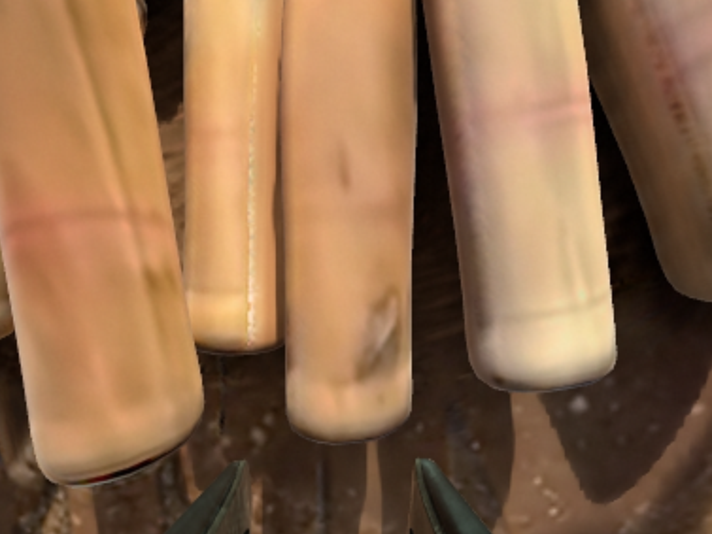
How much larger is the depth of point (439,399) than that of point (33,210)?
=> About 0.060 meters
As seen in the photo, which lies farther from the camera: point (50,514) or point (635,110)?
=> Point (50,514)
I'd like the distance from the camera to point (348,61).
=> About 0.084 meters
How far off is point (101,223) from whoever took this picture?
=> About 0.071 meters
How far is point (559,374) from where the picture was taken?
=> About 0.085 meters
